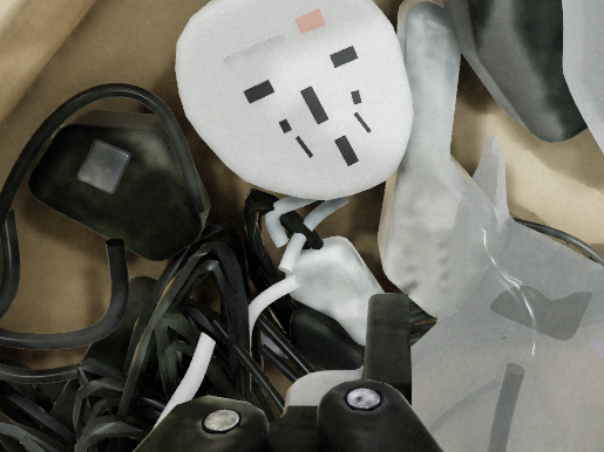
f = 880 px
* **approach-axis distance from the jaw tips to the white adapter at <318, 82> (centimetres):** 5
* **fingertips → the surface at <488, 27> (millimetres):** 69
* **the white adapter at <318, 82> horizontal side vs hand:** left
